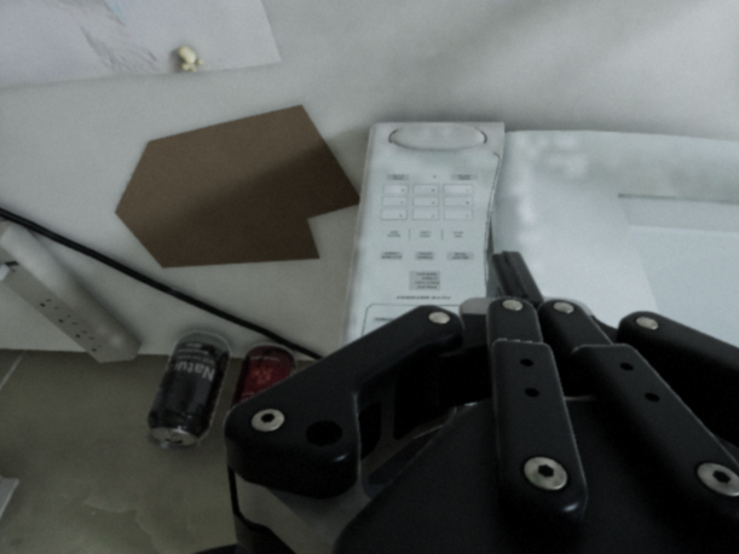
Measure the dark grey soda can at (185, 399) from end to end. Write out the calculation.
Real size ≈ 13.2 cm
Endpoints: (169, 449), (208, 331)
Size in pixels = sqrt((208 - 169)^2 + (449 - 331)^2) = 124 px
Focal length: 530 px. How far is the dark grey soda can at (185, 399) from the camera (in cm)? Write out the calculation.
Depth = focal length * real size / size in pixels = 530 * 13.2 / 124 = 56.4 cm
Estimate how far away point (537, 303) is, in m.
0.136
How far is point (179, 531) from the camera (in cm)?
55.6
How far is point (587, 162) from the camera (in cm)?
34.9
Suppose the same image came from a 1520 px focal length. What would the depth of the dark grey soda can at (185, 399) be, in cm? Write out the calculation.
Depth = focal length * real size / size in pixels = 1520 * 13.2 / 124 = 161.8 cm
